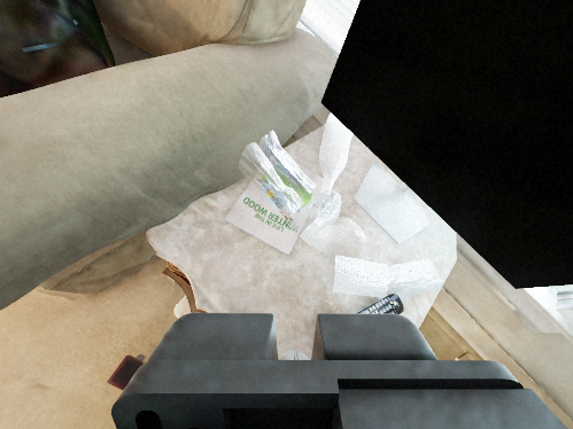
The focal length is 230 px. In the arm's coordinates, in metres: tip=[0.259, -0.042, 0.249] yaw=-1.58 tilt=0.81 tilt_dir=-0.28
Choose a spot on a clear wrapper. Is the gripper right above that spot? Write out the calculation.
Clear wrapper: pixel (272, 186)
Where the gripper would land: (247, 335)
Error right in the picture ≈ 0.017 m
Error up in the picture ≈ 0.276 m
Picture right, in the arm's axes = (cos(yaw), sin(yaw)) = (cos(-1.58), sin(-1.58)) = (-0.009, -1.000)
Picture up, in the arm's axes = (-sin(yaw), cos(yaw)) = (1.000, -0.009)
Move = error right × picture right + error up × picture up = 0.017 × (-0.009, -1.000) + 0.276 × (1.000, -0.009) = (0.276, -0.019) m
Target = tip + move = (0.259, -0.042) + (0.276, -0.019) = (0.535, -0.061) m
Distance to move = √(0.276² + (-0.019)²) = 0.277 m
Lined up (within 0.02 m)? 0.277 ≥ 0.02, so no
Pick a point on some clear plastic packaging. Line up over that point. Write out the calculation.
Clear plastic packaging: pixel (308, 219)
Where the gripper would land: (247, 335)
Error right in the picture ≈ 0.090 m
Error up in the picture ≈ 0.206 m
Picture right, in the arm's axes = (cos(yaw), sin(yaw)) = (cos(-1.58), sin(-1.58)) = (-0.009, -1.000)
Picture up, in the arm's axes = (-sin(yaw), cos(yaw)) = (1.000, -0.009)
Move = error right × picture right + error up × picture up = 0.090 × (-0.009, -1.000) + 0.206 × (1.000, -0.009) = (0.205, -0.092) m
Target = tip + move = (0.259, -0.042) + (0.205, -0.092) = (0.464, -0.134) m
Distance to move = √(0.205² + (-0.092)²) = 0.225 m
Already lined up (within 0.02 m)? 0.225 ≥ 0.02, so no
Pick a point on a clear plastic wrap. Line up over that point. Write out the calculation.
Clear plastic wrap: pixel (347, 273)
Where the gripper would land: (247, 335)
Error right in the picture ≈ 0.199 m
Error up in the picture ≈ 0.118 m
Picture right, in the arm's axes = (cos(yaw), sin(yaw)) = (cos(-1.58), sin(-1.58)) = (-0.009, -1.000)
Picture up, in the arm's axes = (-sin(yaw), cos(yaw)) = (1.000, -0.009)
Move = error right × picture right + error up × picture up = 0.199 × (-0.009, -1.000) + 0.118 × (1.000, -0.009) = (0.116, -0.200) m
Target = tip + move = (0.259, -0.042) + (0.116, -0.200) = (0.375, -0.242) m
Distance to move = √(0.116² + (-0.200)²) = 0.231 m
Already lined up (within 0.02 m)? 0.231 ≥ 0.02, so no
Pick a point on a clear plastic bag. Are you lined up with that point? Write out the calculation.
Clear plastic bag: pixel (279, 158)
Where the gripper would land: (247, 335)
Error right in the picture ≈ 0.026 m
Error up in the picture ≈ 0.337 m
Picture right, in the arm's axes = (cos(yaw), sin(yaw)) = (cos(-1.58), sin(-1.58)) = (-0.009, -1.000)
Picture up, in the arm's axes = (-sin(yaw), cos(yaw)) = (1.000, -0.009)
Move = error right × picture right + error up × picture up = 0.026 × (-0.009, -1.000) + 0.337 × (1.000, -0.009) = (0.337, -0.029) m
Target = tip + move = (0.259, -0.042) + (0.337, -0.029) = (0.596, -0.071) m
Distance to move = √(0.337² + (-0.029)²) = 0.338 m
Lined up (within 0.02 m)? 0.338 ≥ 0.02, so no
